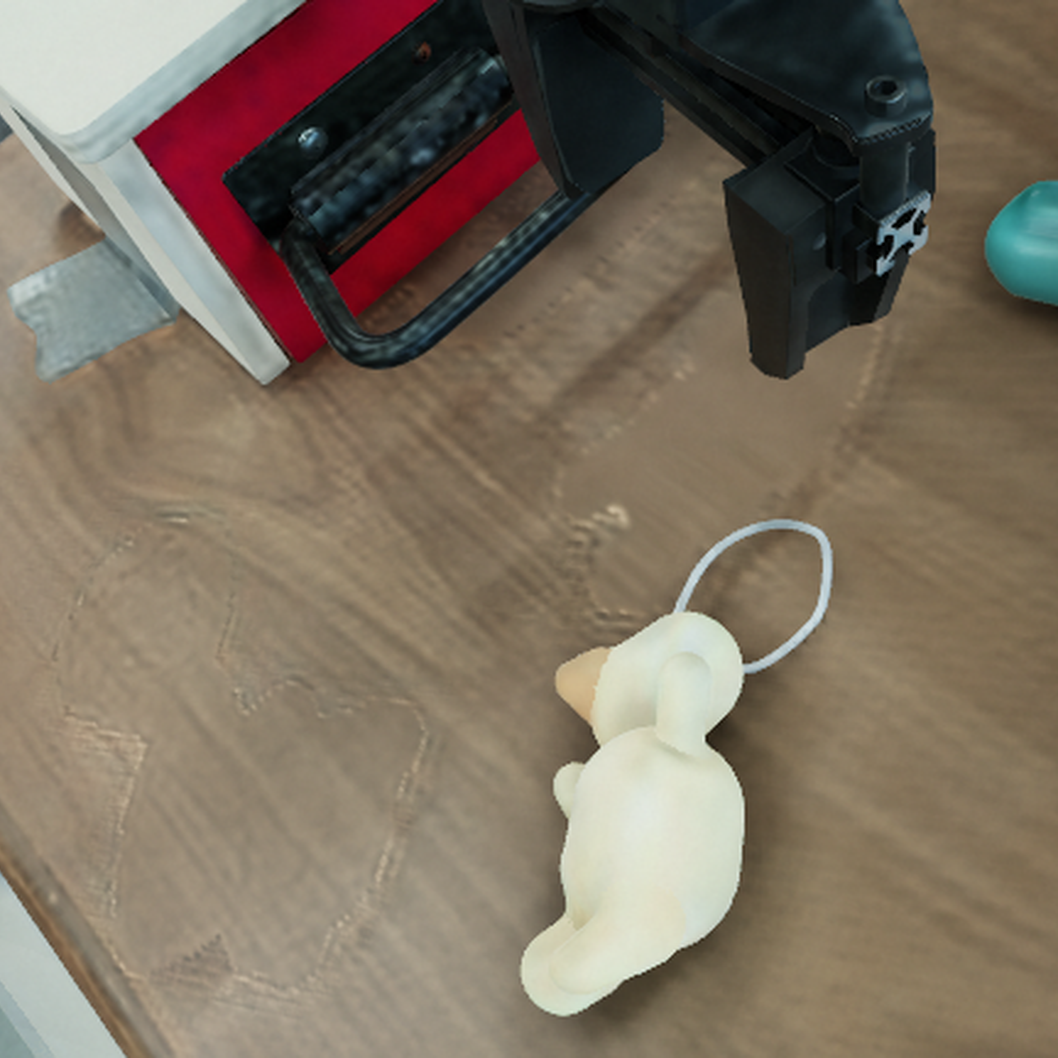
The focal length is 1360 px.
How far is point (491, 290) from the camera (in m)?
0.323
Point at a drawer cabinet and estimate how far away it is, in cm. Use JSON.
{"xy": [60, 52], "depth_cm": 31.3}
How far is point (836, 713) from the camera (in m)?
0.290
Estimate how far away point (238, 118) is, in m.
0.324
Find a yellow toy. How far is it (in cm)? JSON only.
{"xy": [635, 870], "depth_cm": 25.3}
